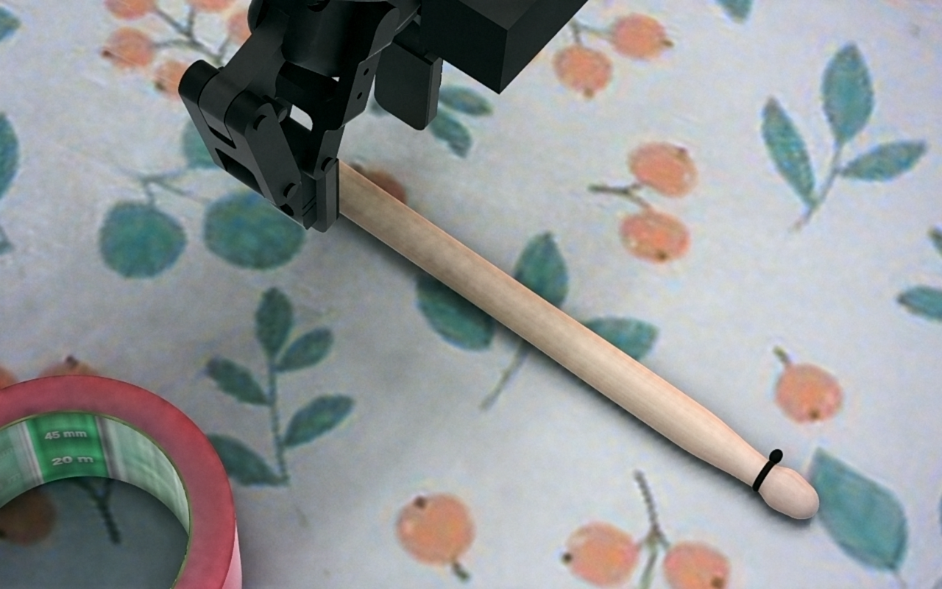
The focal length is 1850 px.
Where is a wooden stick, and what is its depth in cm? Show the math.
Pixel: (464, 269)
Edges: (559, 363), (584, 326)
Size in pixels = sqrt((584 - 559)^2 + (363 - 326)^2) = 45 px
True size ≈ 1.5 cm
Distance from the camera = focal length * true size / size in pixels = 1850 * 1.5 / 45 = 61.7 cm
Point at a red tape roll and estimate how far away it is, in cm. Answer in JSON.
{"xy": [124, 415], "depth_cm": 55.8}
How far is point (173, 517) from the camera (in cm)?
59.0
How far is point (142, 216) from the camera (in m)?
0.647
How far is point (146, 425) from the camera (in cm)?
55.7
